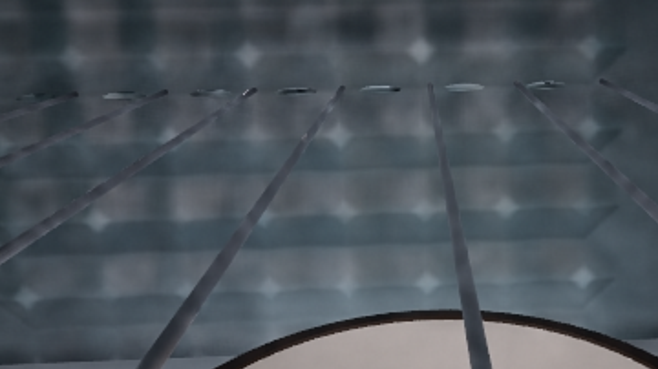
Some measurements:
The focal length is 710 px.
| point x=83, y=90 camera depth | 24.1 cm |
| distance from camera to point x=116, y=358 | 26.5 cm |
| real distance point x=128, y=99 to point x=33, y=44 | 3.2 cm |
| depth of point x=128, y=99 | 24.2 cm |
